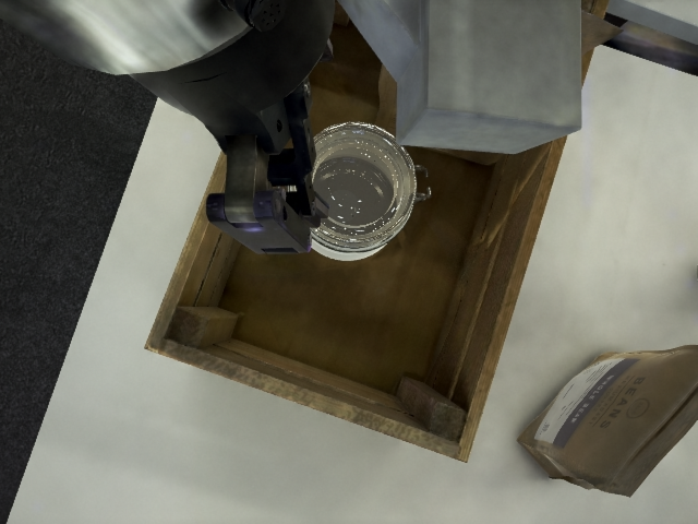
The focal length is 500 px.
<question>Pick the farther one: the spot at 456,491 or the brown paper bag @ 608,429. Return JSON.</question>
<answer>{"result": "spot at 456,491"}</answer>
<question>Depth to the spot at 676,402, please. Answer in metres. Return JSON.</question>
<answer>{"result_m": 0.318}</answer>
<question>The brown paper bag @ 608,429 and the spot at 676,402: distance? Answer in metres. Return JSON.</question>
<answer>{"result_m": 0.050}</answer>
<question>Need the closer of the spot at 334,271 and the spot at 609,423 to the camera. Return JSON.</question>
<answer>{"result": "spot at 609,423"}</answer>
<question>the camera and the spot at 628,4 more than 1.2 m apart? Return JSON.</question>
<answer>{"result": false}</answer>
<question>depth from camera for the spot at 506,168
Answer in metres. Return JSON.</question>
<answer>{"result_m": 0.441}</answer>
